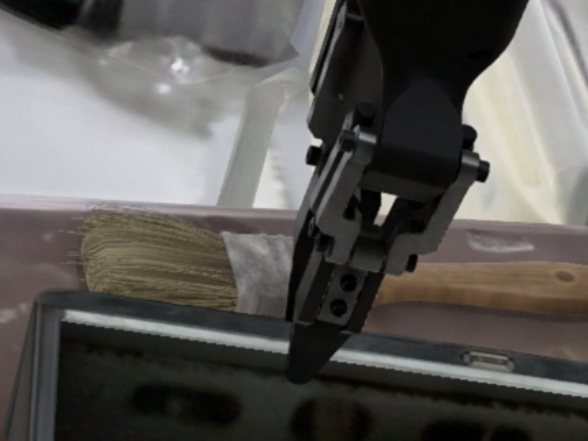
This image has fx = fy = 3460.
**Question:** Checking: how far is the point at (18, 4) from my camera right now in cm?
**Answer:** 276 centimeters.

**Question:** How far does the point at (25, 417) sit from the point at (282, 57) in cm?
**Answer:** 173 centimeters.

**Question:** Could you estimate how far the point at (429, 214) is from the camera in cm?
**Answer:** 101 centimeters.

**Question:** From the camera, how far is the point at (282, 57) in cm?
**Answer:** 275 centimeters.

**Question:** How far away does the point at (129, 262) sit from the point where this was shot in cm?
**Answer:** 117 centimeters.

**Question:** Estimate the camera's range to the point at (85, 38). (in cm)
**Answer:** 275 centimeters.

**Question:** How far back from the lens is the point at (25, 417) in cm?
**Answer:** 103 centimeters.

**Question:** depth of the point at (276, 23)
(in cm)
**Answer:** 274 centimeters.

